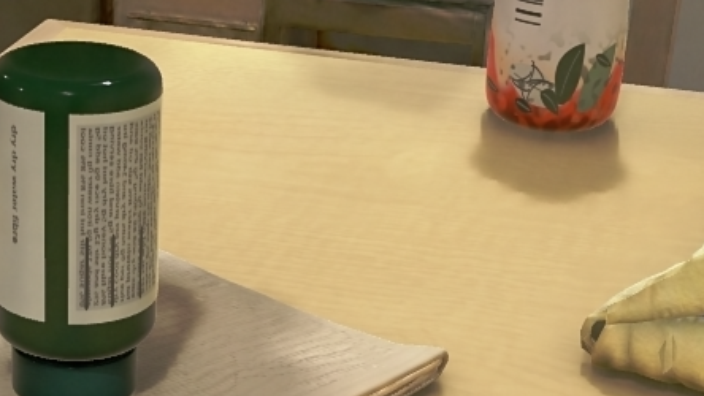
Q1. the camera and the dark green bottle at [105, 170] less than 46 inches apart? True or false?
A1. true

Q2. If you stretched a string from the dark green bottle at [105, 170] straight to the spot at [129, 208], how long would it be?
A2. It comes to 0.6 inches.

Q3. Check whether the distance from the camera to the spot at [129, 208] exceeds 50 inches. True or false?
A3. false

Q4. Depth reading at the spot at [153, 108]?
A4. About 20.5 inches.

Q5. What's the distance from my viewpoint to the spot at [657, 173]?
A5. The camera is 32.5 inches from the spot at [657, 173].

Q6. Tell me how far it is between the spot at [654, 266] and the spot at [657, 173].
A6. Around 4.3 inches.

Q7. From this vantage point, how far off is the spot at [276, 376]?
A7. 22.9 inches or so.

